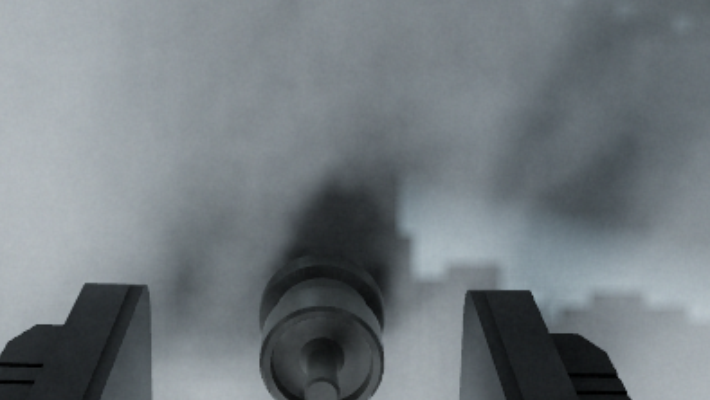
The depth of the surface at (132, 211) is 6.4 in.
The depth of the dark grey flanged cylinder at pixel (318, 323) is 6.0 in.
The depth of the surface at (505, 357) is 5.4 in.
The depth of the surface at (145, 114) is 6.3 in.
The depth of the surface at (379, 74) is 6.2 in.
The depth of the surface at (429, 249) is 6.5 in.
